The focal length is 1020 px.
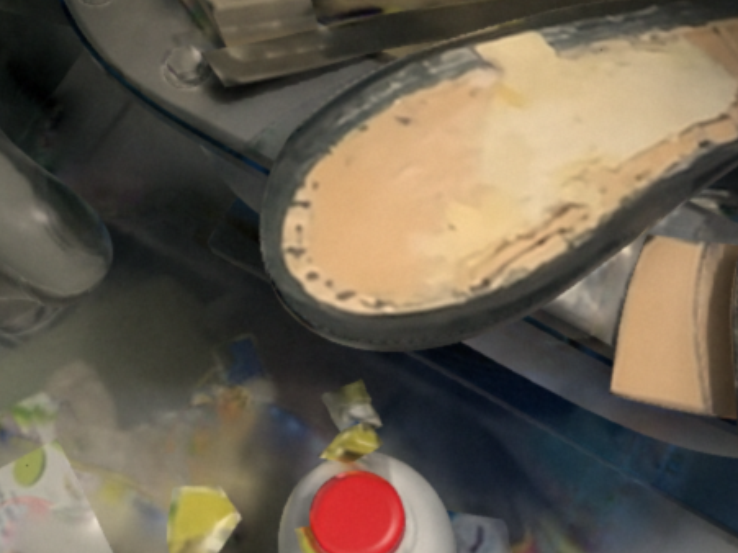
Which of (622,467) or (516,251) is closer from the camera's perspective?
(516,251)

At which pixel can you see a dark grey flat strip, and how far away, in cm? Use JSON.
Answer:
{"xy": [311, 51], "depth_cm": 34.5}

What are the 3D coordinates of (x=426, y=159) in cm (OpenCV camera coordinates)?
(1.7, -3.6, 31.2)

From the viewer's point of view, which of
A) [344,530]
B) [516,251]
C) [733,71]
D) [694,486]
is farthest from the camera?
[694,486]

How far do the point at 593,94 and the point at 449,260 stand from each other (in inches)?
3.28

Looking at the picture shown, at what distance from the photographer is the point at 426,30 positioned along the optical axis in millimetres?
356

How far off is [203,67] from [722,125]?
173mm

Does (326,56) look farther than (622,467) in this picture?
No

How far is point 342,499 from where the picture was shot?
0.440 m

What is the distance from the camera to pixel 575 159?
31.7 cm

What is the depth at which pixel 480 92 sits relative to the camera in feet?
1.082

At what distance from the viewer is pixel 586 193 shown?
31.0cm

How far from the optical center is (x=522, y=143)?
31.9 centimetres

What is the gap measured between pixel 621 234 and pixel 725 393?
0.174ft

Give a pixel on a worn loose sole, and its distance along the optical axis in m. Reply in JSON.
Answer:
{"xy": [715, 79], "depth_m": 0.341}

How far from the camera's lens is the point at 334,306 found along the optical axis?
11.21 inches

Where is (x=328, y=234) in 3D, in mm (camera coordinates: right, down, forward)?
(-12, -12, 296)

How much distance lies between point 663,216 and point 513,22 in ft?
0.287

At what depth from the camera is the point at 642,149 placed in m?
0.322
